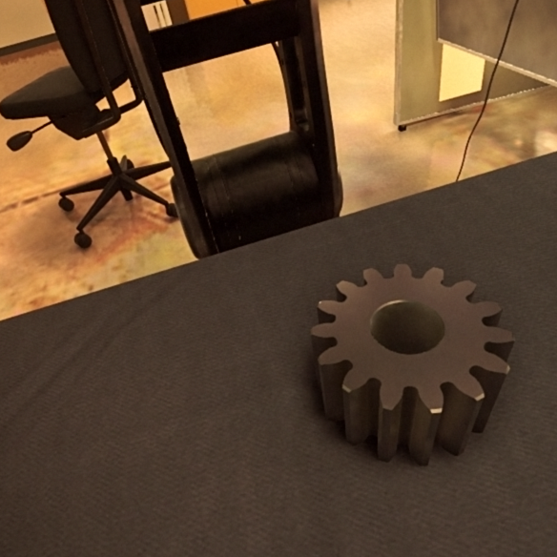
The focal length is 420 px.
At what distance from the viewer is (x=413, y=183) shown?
178.4 cm

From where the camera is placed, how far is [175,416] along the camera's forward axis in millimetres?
114

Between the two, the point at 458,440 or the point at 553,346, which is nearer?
the point at 458,440

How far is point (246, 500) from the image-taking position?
0.313 ft

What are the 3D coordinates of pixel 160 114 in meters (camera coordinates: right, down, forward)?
(-0.107, -0.147, 0.380)

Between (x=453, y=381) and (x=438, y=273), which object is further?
(x=438, y=273)

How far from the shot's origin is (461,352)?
0.088 metres

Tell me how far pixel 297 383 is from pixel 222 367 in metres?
0.024

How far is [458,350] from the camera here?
0.088 meters

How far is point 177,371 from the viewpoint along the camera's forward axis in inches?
4.95

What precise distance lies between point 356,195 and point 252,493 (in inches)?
69.61

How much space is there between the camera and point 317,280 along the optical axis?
146 mm

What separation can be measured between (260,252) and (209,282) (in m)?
0.024

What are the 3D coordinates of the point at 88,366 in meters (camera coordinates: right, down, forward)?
(-0.062, 0.029, 0.132)

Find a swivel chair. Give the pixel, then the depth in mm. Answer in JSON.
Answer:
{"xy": [105, 61], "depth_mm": 1535}

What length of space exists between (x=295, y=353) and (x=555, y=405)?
2.59 inches

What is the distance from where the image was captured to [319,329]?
0.097 m

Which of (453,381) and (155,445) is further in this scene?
(155,445)
